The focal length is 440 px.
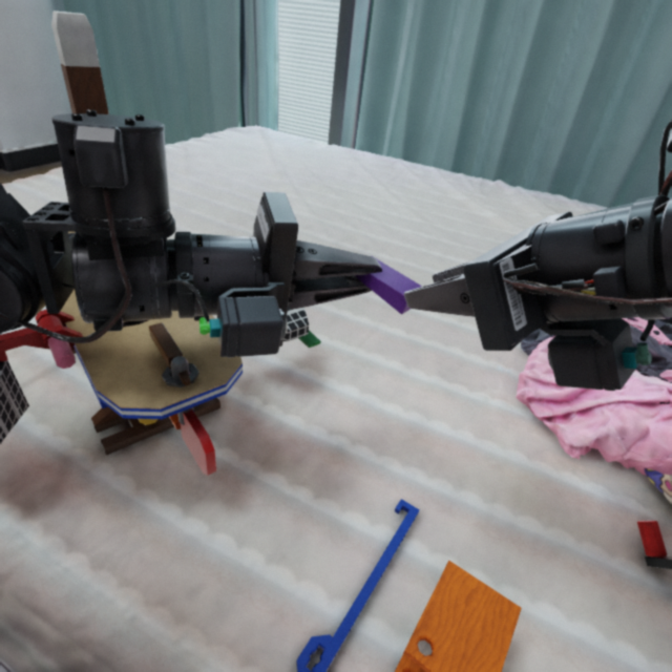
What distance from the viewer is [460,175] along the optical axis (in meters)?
1.40

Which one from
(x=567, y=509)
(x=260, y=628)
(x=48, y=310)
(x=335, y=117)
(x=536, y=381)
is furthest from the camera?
(x=335, y=117)

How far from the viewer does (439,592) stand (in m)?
0.31

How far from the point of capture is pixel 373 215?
1.05 m

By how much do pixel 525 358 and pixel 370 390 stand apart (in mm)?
249

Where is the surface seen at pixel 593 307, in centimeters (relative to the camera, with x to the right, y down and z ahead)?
(13.1, -1.5, 22.5)

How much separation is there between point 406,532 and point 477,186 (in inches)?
45.84

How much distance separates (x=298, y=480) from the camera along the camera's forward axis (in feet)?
1.45

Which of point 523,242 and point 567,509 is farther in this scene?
point 567,509

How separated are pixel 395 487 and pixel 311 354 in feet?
0.74

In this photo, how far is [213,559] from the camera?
37.3 centimetres

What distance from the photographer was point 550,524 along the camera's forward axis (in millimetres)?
431

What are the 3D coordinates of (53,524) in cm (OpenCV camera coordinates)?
(-24.7, 16.5, 38.6)

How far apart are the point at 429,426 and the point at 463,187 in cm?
98.7

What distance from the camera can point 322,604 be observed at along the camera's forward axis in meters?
0.35

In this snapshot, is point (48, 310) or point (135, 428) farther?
point (135, 428)

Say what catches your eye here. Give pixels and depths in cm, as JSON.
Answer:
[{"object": "mast", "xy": [72, 46], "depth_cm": 29.9}, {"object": "long thin blue bar", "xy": [359, 603], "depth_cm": 35.0}, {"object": "red blade", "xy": [195, 432], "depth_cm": 35.6}, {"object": "brown handle", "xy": [171, 352], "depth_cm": 35.1}]

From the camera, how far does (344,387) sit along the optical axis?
557 mm
